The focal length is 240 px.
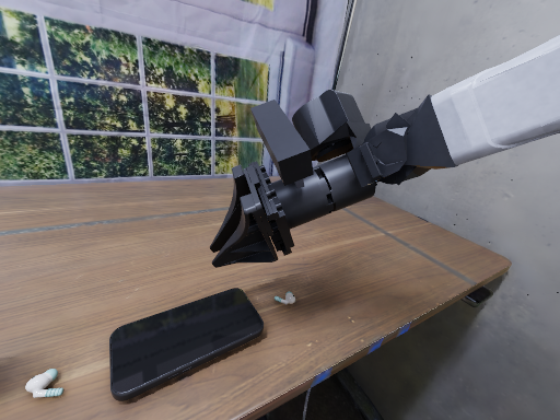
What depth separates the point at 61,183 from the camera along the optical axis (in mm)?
681

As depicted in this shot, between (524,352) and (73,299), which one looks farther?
(524,352)

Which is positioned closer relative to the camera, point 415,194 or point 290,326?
point 290,326

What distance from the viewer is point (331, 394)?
108.0cm

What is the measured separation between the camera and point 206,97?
0.787 m

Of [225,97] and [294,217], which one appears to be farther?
[225,97]

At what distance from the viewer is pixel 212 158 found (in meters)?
0.867

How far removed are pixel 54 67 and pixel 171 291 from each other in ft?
2.196

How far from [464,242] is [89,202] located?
1.006m

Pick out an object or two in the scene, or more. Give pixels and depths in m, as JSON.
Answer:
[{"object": "earbud", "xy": [36, 383], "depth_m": 0.233}, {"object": "black phone", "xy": [164, 335], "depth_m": 0.290}]

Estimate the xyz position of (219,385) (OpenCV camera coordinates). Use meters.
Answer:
(-0.067, 0.193, 0.264)

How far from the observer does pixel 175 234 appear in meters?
0.523

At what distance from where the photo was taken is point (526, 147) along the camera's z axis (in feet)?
1.900

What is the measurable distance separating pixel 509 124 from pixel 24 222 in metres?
0.754

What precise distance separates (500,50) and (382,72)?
0.351m

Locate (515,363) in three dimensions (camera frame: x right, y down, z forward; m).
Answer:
(0.614, 0.400, 0.626)

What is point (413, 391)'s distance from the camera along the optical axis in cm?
87.5

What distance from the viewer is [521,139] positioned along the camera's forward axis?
0.508ft
